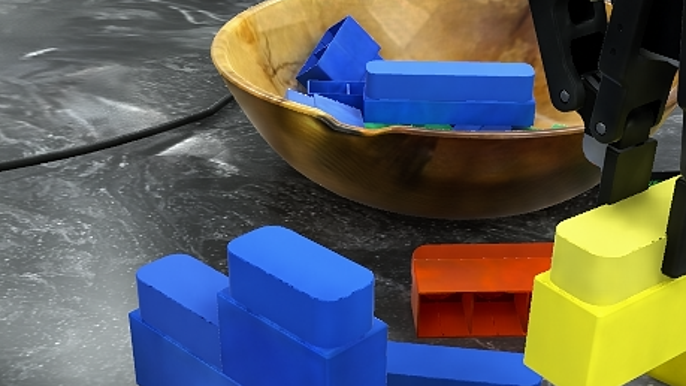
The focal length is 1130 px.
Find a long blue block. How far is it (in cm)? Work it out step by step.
Pixel: (455, 99)
Opposite edges: (363, 91), (533, 94)
Size in the image = sqrt((533 - 363)^2 + (94 - 91)^2) = 170 px
Actual size ≈ 12.5 cm
Distance from the camera = focal length * actual size / size in the image = 1130 * 12.5 / 170 = 83.1 cm
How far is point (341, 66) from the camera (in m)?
0.901
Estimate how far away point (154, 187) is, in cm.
82.4
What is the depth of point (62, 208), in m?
0.793
